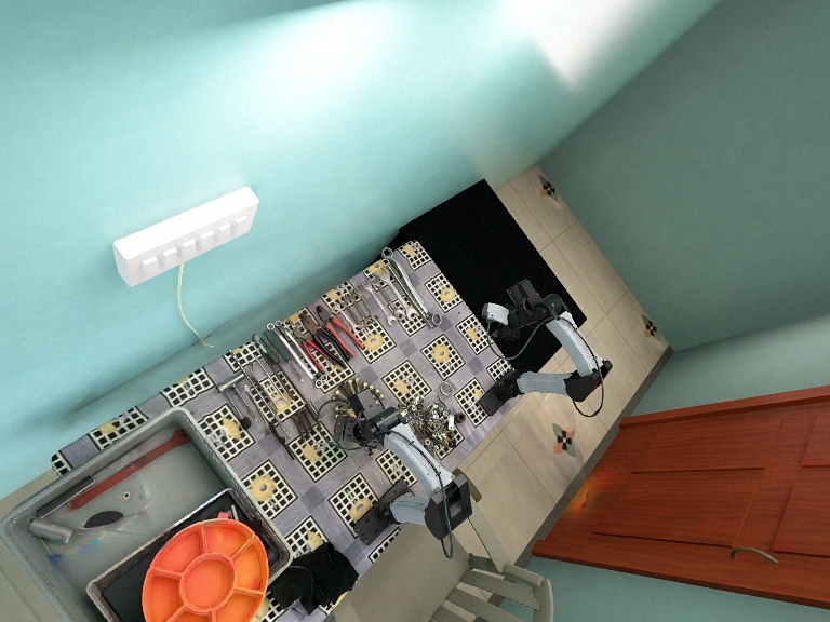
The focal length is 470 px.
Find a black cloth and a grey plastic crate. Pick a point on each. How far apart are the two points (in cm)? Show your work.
Black cloth: pixel (323, 577), depth ≈ 123.1 cm
Grey plastic crate: pixel (166, 496), depth ≈ 114.0 cm
Difference across the image ≈ 43.7 cm
Depth difference = 123.1 - 114.0 = 9.1 cm
Total distance = √(difference across the image² + depth difference²) = √(43.7² + 9.1²) = 44.6 cm
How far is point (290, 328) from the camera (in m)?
1.442
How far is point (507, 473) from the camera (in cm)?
239.2
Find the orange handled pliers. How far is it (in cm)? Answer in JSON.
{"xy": [324, 318], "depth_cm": 149.1}
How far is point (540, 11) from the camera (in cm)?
84.4
